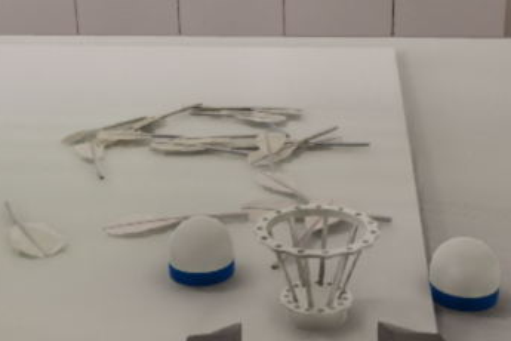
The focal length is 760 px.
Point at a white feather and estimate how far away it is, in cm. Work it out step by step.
Position in the image: (141, 226)
Endpoints: (103, 226), (248, 212)
Span in the image = √((248 − 103)² + (226 − 212)²) = 146 px
True span ≈ 6.8 cm
Depth = focal length × true span / span in the image = 760 × 6.8 / 146 = 35.4 cm
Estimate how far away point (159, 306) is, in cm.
28.3
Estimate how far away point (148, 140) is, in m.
0.485
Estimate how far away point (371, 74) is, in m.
0.660
